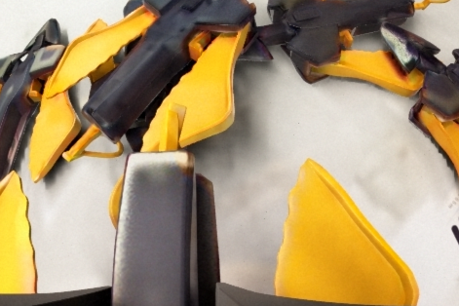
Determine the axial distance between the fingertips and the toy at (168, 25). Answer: 5.9 in from the fingertips.
